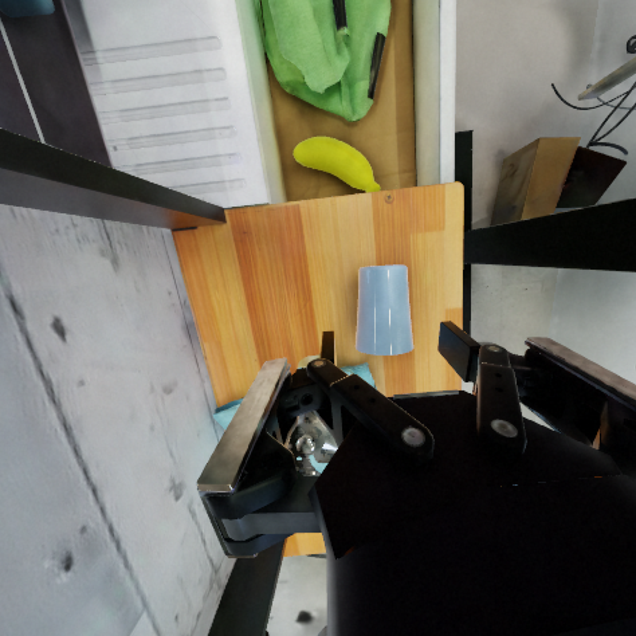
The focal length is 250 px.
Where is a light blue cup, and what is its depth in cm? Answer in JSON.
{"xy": [383, 322], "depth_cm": 18.8}
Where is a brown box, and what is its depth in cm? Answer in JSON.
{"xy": [533, 165], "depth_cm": 59.5}
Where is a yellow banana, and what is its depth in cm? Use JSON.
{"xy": [311, 152], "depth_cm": 25.2}
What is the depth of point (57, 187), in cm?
9.5
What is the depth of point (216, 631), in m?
0.21
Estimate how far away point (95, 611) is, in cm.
12.9
